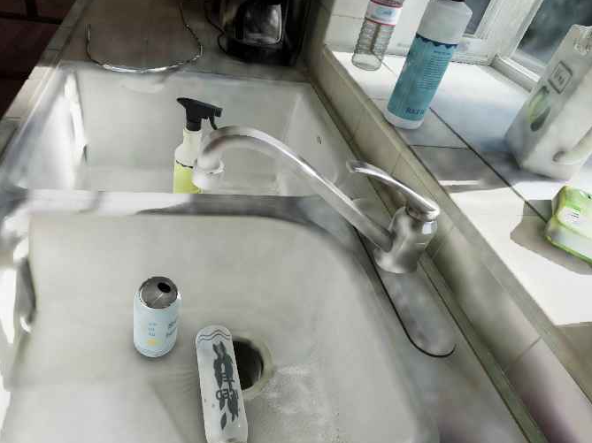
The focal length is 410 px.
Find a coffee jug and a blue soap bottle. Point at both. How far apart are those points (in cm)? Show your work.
Coffee jug: pixel (254, 12), depth: about 96.2 cm
Blue soap bottle: pixel (405, 95), depth: about 60.9 cm
Offset across the image: about 37.2 cm
Depth offset = 96.2 - 60.9 = 35.3 cm
Total distance = sqrt(offset across the image^2 + depth offset^2) = sqrt(37.2^2 + 35.3^2) = 51.3 cm
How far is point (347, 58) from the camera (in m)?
0.866
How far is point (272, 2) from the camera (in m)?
0.953
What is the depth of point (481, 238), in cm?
45.3
